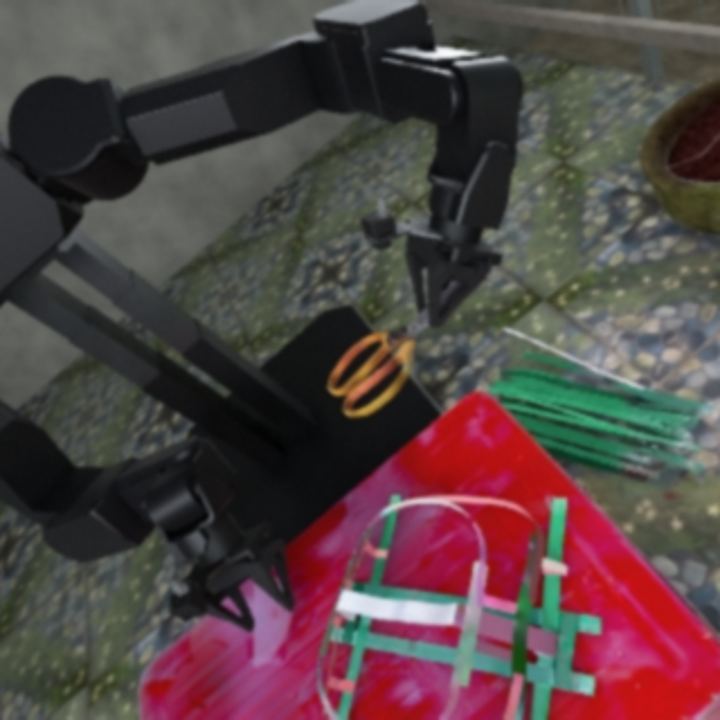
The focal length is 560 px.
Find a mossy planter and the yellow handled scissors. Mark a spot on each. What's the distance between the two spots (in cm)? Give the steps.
Mossy planter: at (696, 165), depth ≈ 126.4 cm
Yellow handled scissors: at (392, 336), depth ≈ 63.1 cm
Gap in the image plane ≈ 77.9 cm
Depth gap = 126.4 − 63.1 = 63.3 cm
Distance = √(gap in the image plane² + depth gap²) = √(77.9² + 63.3²) = 100.4 cm
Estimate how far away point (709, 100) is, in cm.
130.4
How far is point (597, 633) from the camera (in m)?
0.519
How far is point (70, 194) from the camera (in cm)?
72.2
